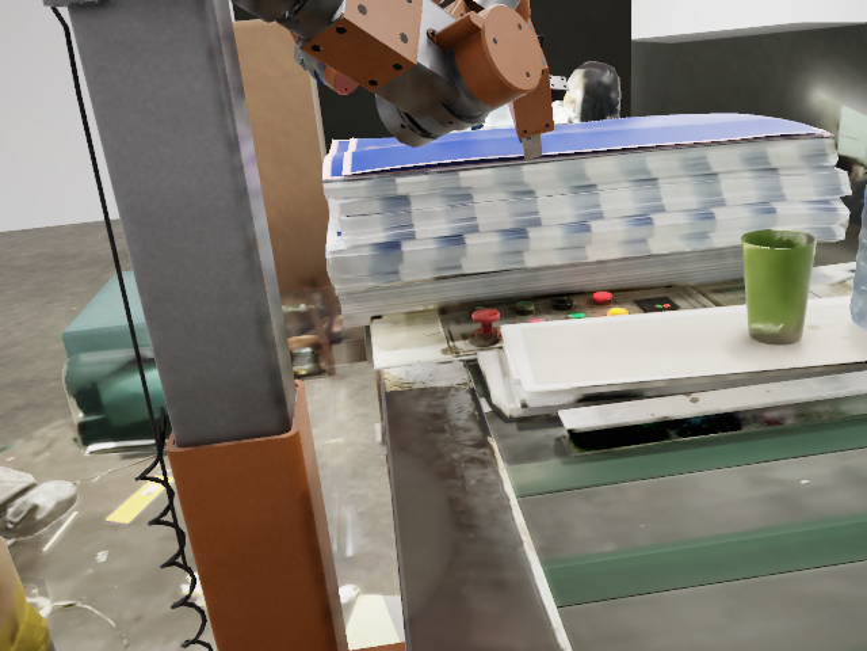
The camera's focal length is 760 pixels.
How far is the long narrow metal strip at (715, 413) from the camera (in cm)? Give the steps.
Physical span ≈ 4.5 cm
Opposite edges: (712, 390), (718, 433)
Apparent span = √((718 − 712)² + (433 − 390)²) = 43 px
Distance = focal length × physical span ÷ apparent span = 760 × 4.5 ÷ 43 = 79.5 cm
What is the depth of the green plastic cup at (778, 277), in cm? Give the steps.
Physical span ≈ 13.3 cm
Opposite edges: (778, 229), (778, 345)
Apparent span = 345 − 229 = 116 px
Distance = focal length × physical span ÷ apparent span = 760 × 13.3 ÷ 116 = 87.1 cm
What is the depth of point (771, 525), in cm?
63.0
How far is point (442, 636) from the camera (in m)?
0.54
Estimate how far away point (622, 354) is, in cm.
87.5
